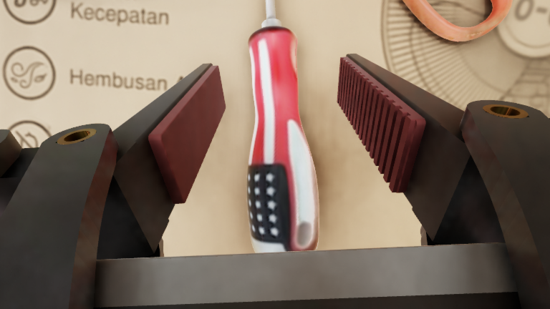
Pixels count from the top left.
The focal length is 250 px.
Input: Does the american-flag screwdriver at (286, 191) appear closer to the camera than the surface at (523, 38) in this picture?
Output: Yes
Input: The orange scissors at (427, 14) further away than the surface at (388, 112)?
Output: Yes
Input: Which is farther from the spot the photo was taken from, the surface at (7, 224) or the surface at (170, 8)? Reply in plain English.
Output: Looking at the surface at (7, 224) and the surface at (170, 8), the one further back is the surface at (170, 8).
Input: Tell me the distance from the camera to the surface at (137, 261). Reply in plain English.
Output: Seen from the camera, the surface at (137, 261) lies at a depth of 2.7 cm.
